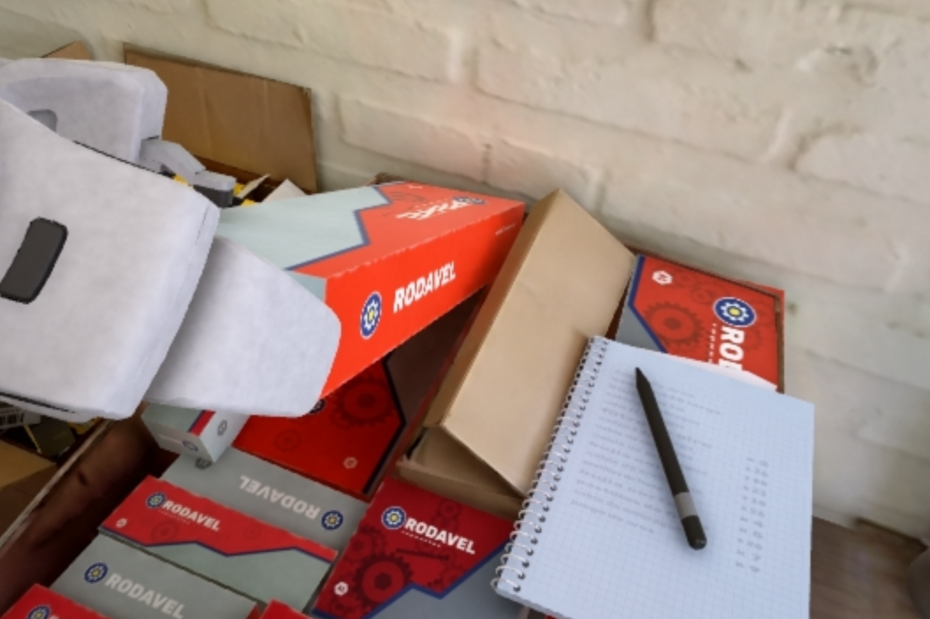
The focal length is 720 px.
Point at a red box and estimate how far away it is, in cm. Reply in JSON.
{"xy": [700, 327], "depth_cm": 57.1}
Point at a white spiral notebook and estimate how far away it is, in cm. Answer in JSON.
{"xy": [589, 549], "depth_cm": 41.2}
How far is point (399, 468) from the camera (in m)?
0.46
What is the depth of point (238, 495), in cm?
46.7
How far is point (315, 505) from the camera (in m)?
0.47
